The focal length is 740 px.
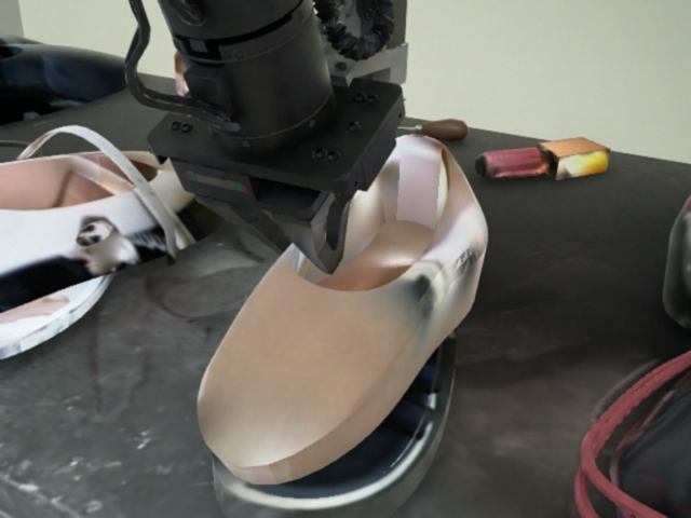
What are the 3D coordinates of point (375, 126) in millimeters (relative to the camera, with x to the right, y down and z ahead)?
(12, -55, 308)

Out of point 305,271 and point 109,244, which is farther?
point 109,244

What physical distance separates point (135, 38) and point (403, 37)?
0.624 ft

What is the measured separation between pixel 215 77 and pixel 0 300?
185mm

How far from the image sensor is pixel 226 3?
0.842 feet

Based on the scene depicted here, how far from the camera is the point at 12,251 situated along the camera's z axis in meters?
0.371

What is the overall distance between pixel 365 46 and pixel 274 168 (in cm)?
7.0

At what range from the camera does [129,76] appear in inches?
9.71

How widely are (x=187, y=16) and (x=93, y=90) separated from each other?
58.2cm

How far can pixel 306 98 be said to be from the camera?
29.7cm

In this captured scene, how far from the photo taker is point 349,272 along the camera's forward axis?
0.408 meters

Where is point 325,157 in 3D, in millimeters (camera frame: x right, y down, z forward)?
(-8, -41, 299)

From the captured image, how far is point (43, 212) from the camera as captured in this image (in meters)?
0.378

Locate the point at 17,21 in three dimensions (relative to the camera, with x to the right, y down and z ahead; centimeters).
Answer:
(-54.7, -39.8, 123.2)

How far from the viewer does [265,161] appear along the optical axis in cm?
30.6

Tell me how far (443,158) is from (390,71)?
0.238ft

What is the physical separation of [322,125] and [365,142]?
0.072 ft

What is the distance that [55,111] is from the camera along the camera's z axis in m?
0.748

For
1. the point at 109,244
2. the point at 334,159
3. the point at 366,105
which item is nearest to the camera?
the point at 334,159

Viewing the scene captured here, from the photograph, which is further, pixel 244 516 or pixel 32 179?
pixel 32 179

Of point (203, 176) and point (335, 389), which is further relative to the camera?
point (203, 176)

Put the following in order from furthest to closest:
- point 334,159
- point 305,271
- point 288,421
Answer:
point 305,271 → point 334,159 → point 288,421

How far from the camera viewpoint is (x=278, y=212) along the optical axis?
0.320m
